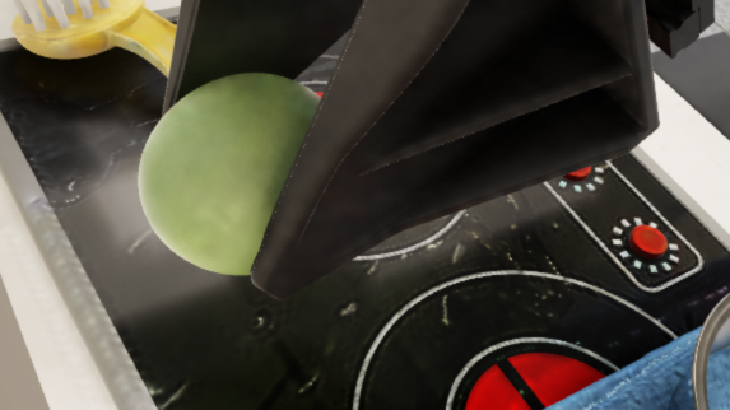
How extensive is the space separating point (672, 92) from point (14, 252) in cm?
24.4

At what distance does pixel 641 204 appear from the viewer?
0.289 m

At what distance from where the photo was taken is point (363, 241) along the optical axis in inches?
6.77

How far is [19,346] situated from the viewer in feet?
0.058

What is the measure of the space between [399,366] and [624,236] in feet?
0.306

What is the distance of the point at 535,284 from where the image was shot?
0.256 metres

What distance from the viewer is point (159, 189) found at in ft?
0.536

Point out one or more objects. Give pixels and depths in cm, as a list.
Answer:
- yellow dish brush [120,17]: 27.2 cm
- green ball [259,129]: 16.0 cm

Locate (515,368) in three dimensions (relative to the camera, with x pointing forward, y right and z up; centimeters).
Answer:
(23.5, 4.0, -4.4)

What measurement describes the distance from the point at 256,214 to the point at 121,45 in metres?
0.133

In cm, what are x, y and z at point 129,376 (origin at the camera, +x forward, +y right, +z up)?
(21.3, -5.6, -4.1)

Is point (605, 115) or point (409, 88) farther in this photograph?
point (605, 115)

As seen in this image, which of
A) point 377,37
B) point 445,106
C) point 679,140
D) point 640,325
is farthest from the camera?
point 679,140

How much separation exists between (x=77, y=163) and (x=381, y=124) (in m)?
0.138

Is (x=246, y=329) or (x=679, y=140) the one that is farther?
(x=679, y=140)

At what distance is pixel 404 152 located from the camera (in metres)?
0.152

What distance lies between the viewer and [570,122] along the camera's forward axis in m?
0.166

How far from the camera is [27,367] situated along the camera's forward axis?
0.058 ft
